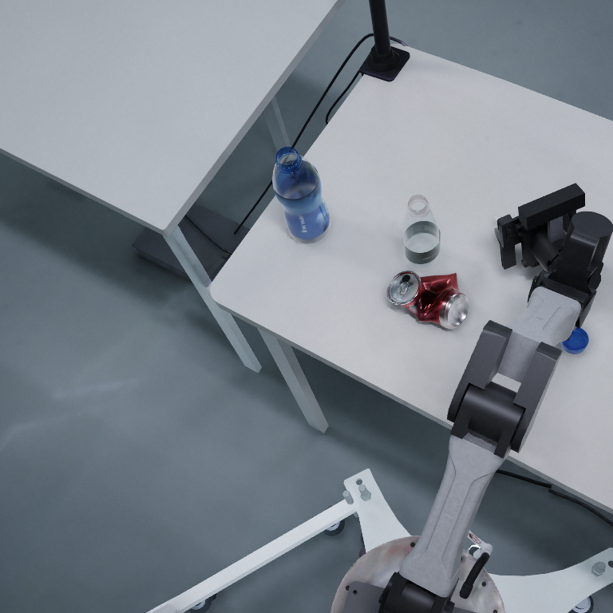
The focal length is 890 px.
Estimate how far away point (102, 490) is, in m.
2.12
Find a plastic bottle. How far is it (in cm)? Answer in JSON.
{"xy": [300, 208], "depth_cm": 136.5}
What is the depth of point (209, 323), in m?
2.28
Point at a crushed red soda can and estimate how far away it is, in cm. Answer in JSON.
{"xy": [437, 296], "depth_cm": 137.7}
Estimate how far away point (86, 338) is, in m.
2.30
